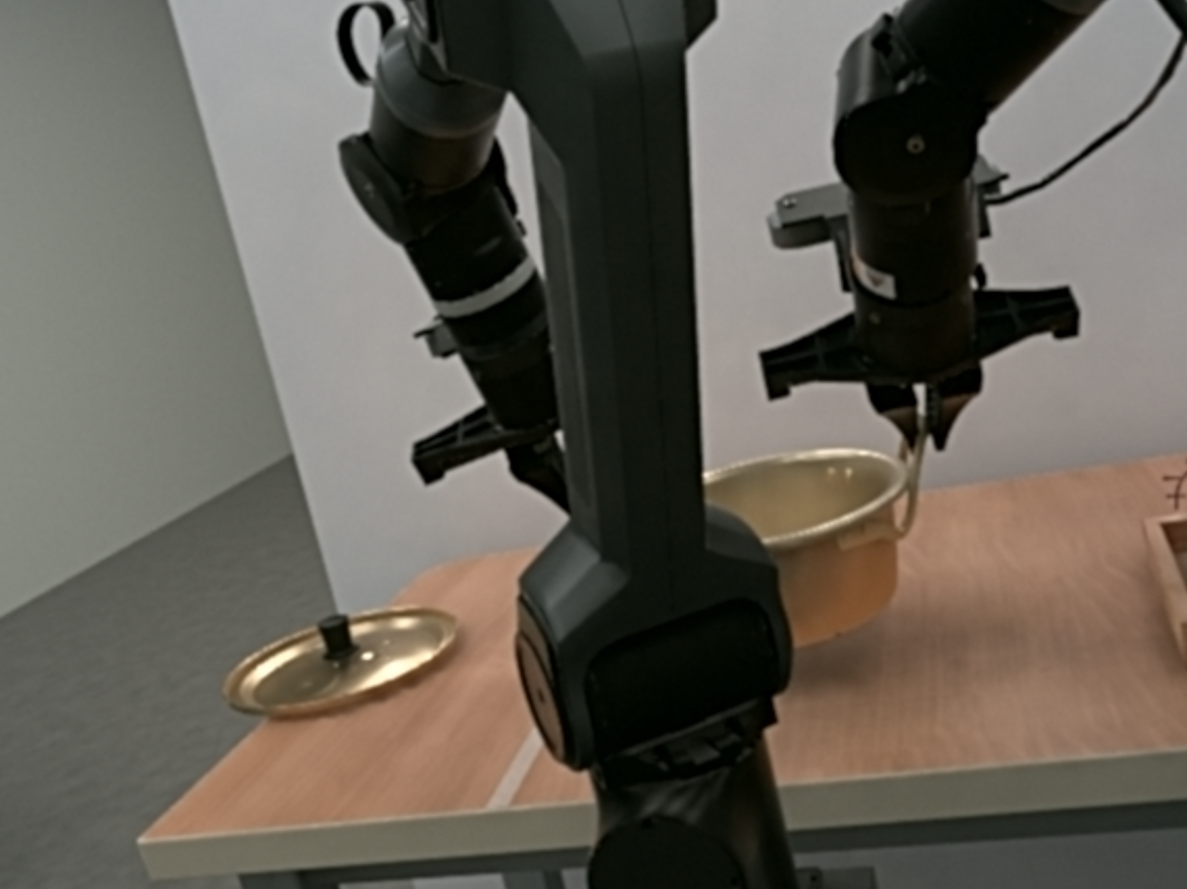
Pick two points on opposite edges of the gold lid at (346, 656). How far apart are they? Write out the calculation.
True size ≈ 17.1 cm
Edge pixels: (223, 698), (456, 620)
Size in the image = √((456 - 223)² + (698 - 620)²) = 246 px
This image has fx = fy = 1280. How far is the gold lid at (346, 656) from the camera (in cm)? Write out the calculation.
Distance = focal length · true size / size in the image = 1280 · 17.1 / 246 = 89.0 cm
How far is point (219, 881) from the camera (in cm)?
220.6
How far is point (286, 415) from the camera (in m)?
1.13
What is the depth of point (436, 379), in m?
1.09
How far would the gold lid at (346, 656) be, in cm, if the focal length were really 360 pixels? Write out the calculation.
Distance = focal length · true size / size in the image = 360 · 17.1 / 246 = 25.0 cm
